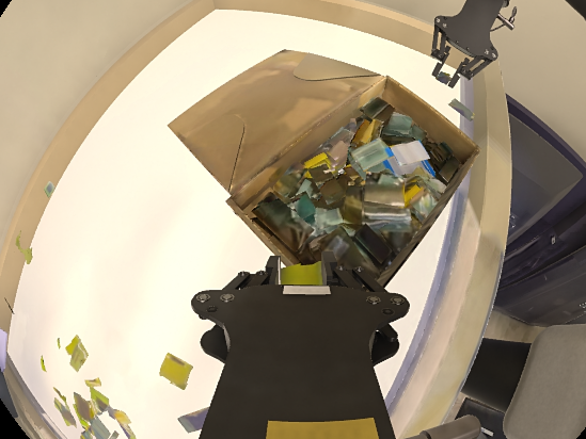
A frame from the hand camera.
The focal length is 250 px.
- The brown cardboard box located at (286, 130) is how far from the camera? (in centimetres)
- Somewhere near 23.1 cm.
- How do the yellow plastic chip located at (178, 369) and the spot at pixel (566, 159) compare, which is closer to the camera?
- Pretty sure it's the yellow plastic chip located at (178, 369).
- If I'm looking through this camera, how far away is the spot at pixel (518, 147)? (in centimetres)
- Estimated at 50.8 cm.
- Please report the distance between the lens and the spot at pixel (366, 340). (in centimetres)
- That's 7.0 cm.
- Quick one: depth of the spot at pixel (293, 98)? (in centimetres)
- Close to 25.6 cm.
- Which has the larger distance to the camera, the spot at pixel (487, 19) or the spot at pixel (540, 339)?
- The spot at pixel (540, 339) sits farther back.
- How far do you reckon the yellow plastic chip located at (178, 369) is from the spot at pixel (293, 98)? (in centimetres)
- Somewhere around 33.9 cm.
